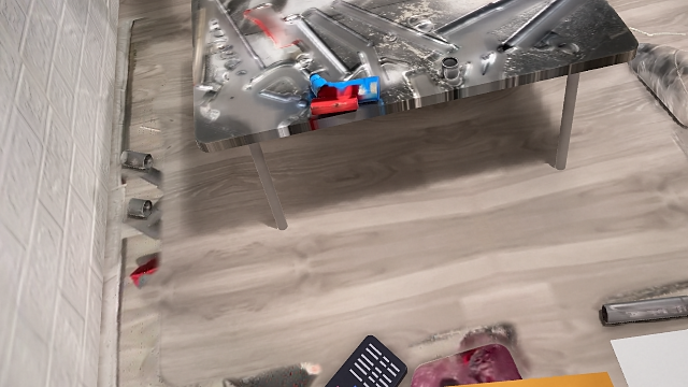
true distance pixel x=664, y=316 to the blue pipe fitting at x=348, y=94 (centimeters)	49
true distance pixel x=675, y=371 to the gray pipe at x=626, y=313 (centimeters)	9
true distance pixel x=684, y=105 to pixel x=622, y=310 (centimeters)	40
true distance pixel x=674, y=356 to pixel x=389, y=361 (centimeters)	35
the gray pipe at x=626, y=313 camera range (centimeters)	82
